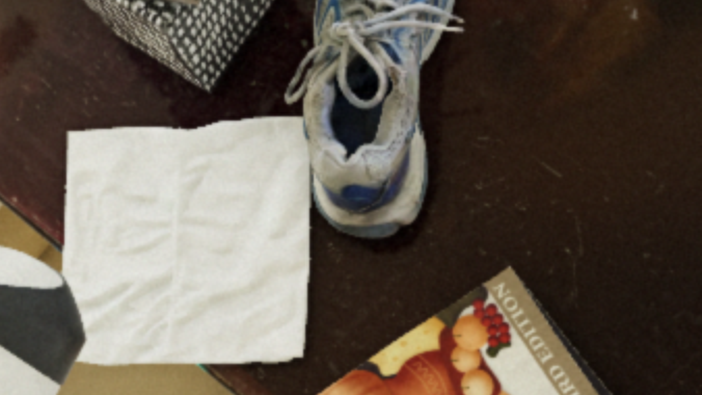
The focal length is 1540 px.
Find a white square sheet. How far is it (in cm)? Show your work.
Location: (202, 277)
Opposite edges: (64, 243), (309, 239)
Size in pixels = sqrt((309 - 64)**2 + (243 - 239)**2) = 245 px
Physical size ~ 20.7 cm
Depth = focal length * physical size / size in pixels = 1540 * 20.7 / 245 = 130.1 cm
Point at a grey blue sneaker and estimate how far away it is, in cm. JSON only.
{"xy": [376, 71], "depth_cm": 113.2}
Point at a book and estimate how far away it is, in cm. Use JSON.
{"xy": [464, 383], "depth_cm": 110.7}
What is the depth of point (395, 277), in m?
1.20
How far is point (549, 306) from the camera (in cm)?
116.2
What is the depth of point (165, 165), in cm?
127.6
